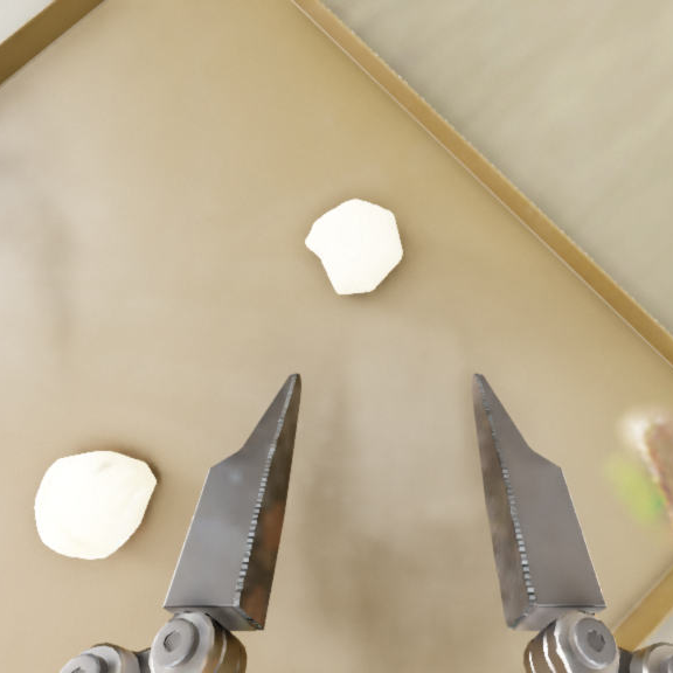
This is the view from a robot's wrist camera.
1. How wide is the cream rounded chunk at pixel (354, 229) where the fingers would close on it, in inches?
Looks like 1.4 in.
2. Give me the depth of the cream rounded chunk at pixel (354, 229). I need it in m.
Depth: 0.167 m.
